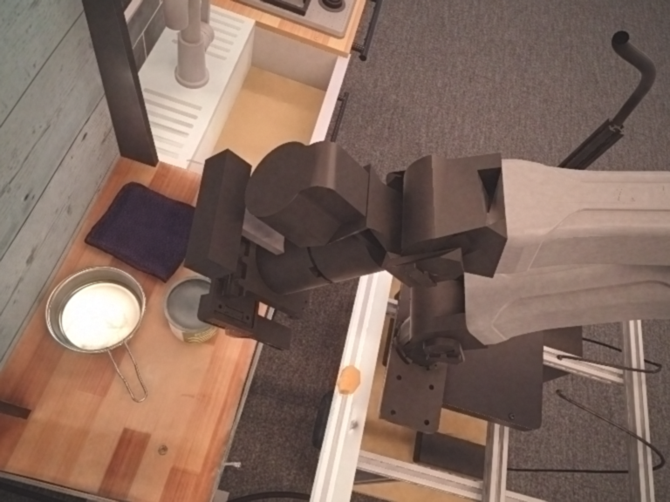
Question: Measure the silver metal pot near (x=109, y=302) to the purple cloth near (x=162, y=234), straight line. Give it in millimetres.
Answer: The silver metal pot near (x=109, y=302) and the purple cloth near (x=162, y=234) are 100 mm apart.

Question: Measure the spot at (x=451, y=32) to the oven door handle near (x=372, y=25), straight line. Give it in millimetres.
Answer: The spot at (x=451, y=32) and the oven door handle near (x=372, y=25) are 920 mm apart.

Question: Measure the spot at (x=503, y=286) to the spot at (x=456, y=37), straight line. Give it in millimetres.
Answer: The spot at (x=503, y=286) and the spot at (x=456, y=37) are 1539 mm apart.

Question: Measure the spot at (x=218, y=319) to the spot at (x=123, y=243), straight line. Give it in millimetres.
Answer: The spot at (x=218, y=319) and the spot at (x=123, y=243) are 273 mm apart.

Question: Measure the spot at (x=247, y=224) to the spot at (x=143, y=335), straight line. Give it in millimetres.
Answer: The spot at (x=247, y=224) and the spot at (x=143, y=335) are 275 mm apart.

